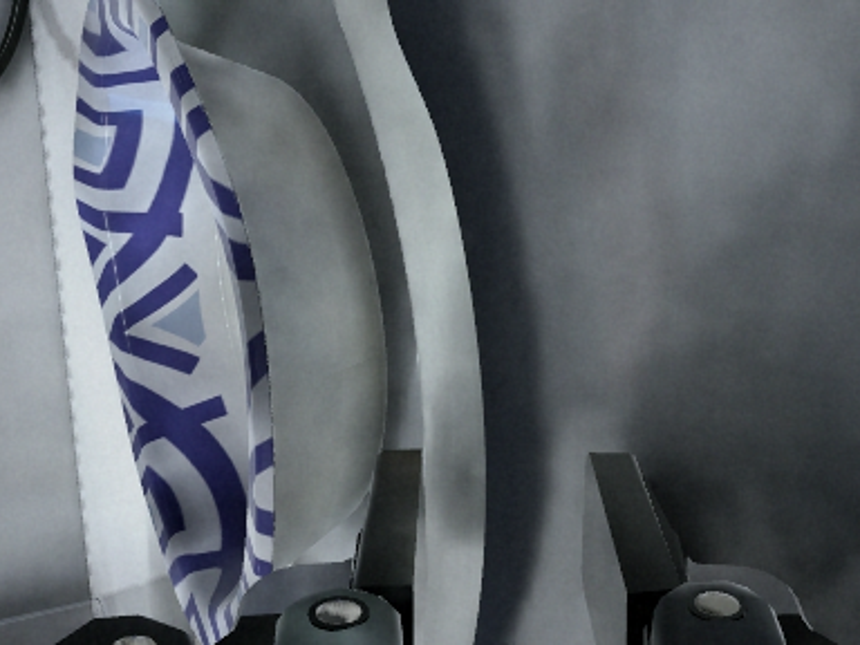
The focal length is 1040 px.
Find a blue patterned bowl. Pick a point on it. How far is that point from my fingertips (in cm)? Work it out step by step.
Where the fingertips would meet: pixel (509, 516), depth: about 14.6 cm
Blue patterned bowl: pixel (184, 247), depth: about 29.0 cm
Ahead = object depth - fingertip depth = 29.0 - 14.6 = 14.4 cm
Right of the fingertips: about -8.4 cm
Down from the fingertips: about -4.8 cm
Distance = sqrt(ahead^2 + right^2 + down^2) = sqrt(14.4^2 + (-8.4)^2 + (-4.8)^2) = 17.3 cm
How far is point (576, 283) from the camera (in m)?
0.155
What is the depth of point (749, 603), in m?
0.101
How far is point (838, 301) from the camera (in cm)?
11.2
